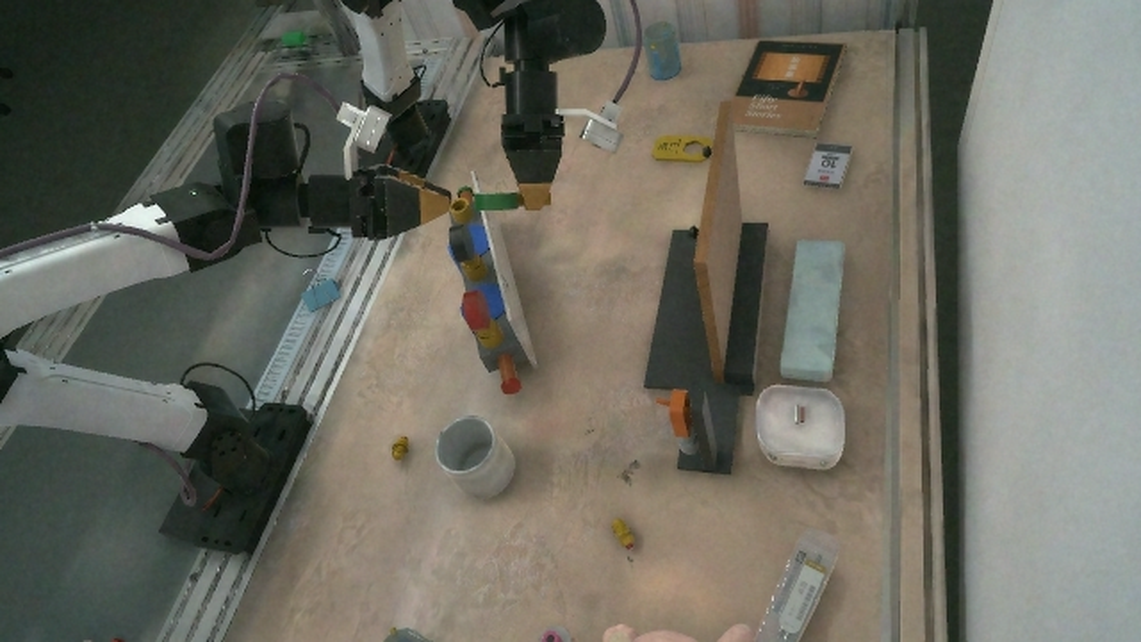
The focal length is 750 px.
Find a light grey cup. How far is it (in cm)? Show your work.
Position in the image: (494, 466)
Edges: (447, 424), (502, 489)
Size in the image = sqrt((502 - 447)**2 + (489 - 424)**2) = 85 px
True size ~ 9.9 cm
Distance = focal length * true size / size in the image = 750 * 9.9 / 85 = 87.4 cm
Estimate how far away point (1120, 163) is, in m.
0.435
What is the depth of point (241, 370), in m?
1.104
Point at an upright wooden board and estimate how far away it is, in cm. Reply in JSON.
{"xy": [722, 286], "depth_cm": 83.1}
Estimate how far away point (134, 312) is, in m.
1.238
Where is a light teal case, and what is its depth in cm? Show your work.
Position in the image: (810, 341)
Edges: (788, 306), (837, 312)
Size in the image = sqrt((837 - 788)**2 + (312 - 306)**2) = 49 px
True size ~ 5.7 cm
Distance = focal length * true size / size in the image = 750 * 5.7 / 49 = 87.2 cm
